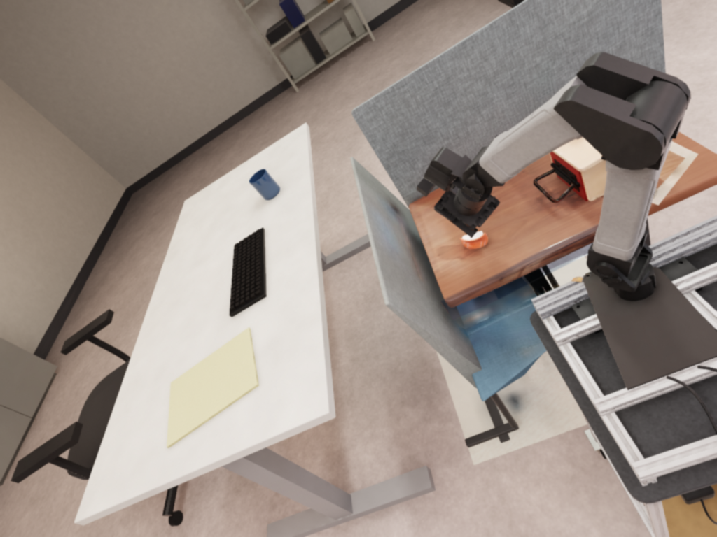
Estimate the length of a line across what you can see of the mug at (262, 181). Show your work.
True size ~ 12.3 cm
Edges: (255, 173), (275, 196)
Size in pixels = sqrt((275 - 255)**2 + (196 - 173)**2) = 30 px
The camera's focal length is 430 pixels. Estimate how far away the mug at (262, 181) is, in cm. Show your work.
Depth = focal length * true size / size in pixels = 430 * 12.3 / 30 = 176.3 cm
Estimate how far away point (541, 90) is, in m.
1.082
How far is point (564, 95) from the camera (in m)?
0.491
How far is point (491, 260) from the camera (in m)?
0.964
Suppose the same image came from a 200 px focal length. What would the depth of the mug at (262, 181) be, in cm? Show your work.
Depth = focal length * true size / size in pixels = 200 * 12.3 / 30 = 82.0 cm
